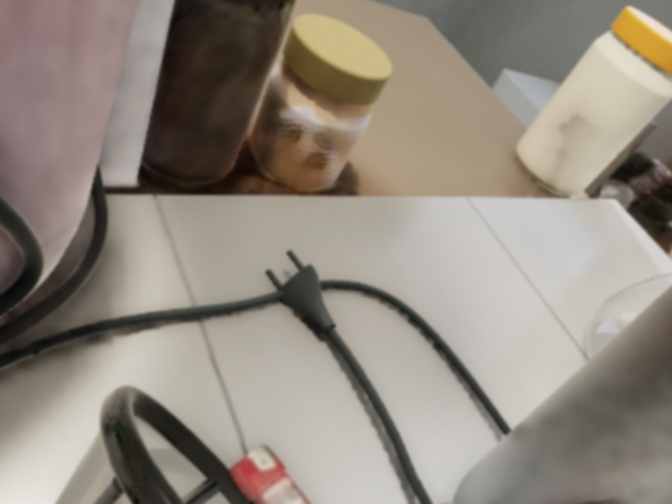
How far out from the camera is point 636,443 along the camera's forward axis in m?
0.17

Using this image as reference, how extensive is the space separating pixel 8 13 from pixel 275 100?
0.857 feet

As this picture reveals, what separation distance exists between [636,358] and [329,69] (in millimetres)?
270

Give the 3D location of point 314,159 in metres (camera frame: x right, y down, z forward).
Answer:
(-0.016, -0.071, 0.418)

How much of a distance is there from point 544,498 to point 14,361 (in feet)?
0.77

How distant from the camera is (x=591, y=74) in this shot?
1.913ft

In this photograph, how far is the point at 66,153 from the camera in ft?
0.70

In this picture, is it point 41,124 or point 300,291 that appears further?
point 300,291

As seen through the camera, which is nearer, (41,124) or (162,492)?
(162,492)

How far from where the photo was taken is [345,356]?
32.0cm

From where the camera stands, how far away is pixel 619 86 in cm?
56.4

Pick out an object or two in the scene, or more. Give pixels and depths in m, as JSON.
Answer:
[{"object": "yellow-lidded jar", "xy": [301, 119], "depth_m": 0.395}, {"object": "black power cord", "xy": [312, 308], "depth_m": 0.333}]

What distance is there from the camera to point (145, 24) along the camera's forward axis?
29.4cm

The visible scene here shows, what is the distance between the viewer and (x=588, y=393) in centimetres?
20.5

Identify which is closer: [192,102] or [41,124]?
[41,124]

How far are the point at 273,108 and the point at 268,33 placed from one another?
0.283ft

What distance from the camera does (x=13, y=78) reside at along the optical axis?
164 mm

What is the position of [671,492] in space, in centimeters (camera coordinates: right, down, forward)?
(10.3, 7.3, 15.6)
